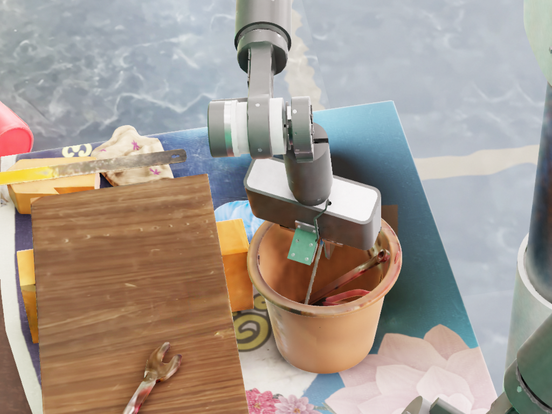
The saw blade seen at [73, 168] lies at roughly 204 cm from the camera.
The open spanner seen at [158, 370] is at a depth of 168 cm.
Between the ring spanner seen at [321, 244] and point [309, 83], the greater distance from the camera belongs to point [309, 83].
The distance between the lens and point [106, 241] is 182 cm.
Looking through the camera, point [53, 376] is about 169 cm away.
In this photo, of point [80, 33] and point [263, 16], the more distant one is point [80, 33].
